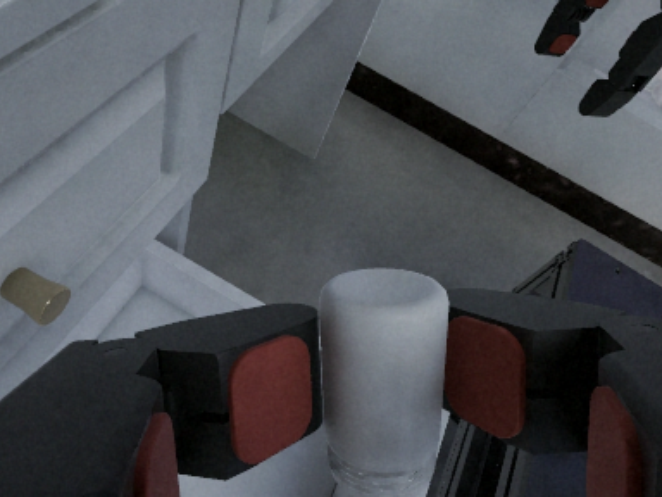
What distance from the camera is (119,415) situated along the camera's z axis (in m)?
0.101

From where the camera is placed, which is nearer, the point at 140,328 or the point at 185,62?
the point at 185,62

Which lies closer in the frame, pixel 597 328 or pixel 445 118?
pixel 597 328

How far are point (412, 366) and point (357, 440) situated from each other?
0.031 meters

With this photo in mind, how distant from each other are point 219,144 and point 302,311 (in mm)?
1039

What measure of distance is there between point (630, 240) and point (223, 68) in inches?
53.88

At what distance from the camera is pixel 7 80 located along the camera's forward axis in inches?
6.46

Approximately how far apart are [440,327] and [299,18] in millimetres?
357

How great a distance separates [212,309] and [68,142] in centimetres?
32.2

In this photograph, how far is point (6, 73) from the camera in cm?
16.2

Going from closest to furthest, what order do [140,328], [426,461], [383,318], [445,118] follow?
[383,318] → [426,461] → [140,328] → [445,118]

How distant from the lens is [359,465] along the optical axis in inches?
6.36

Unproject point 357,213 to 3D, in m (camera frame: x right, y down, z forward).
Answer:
(0.060, -0.080, 1.167)

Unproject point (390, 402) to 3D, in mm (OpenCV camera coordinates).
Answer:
(18, 46, 152)

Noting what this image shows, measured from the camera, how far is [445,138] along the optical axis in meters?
1.386

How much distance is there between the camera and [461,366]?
165 millimetres

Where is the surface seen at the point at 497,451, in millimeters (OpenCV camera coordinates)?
(203, 247, 633)

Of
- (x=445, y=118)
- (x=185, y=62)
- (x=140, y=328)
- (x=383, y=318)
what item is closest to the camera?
(x=383, y=318)

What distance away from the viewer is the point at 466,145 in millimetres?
1377

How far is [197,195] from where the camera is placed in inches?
41.39

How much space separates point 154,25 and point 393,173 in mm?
1078

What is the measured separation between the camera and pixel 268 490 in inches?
19.29

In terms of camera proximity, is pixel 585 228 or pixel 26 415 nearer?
pixel 26 415
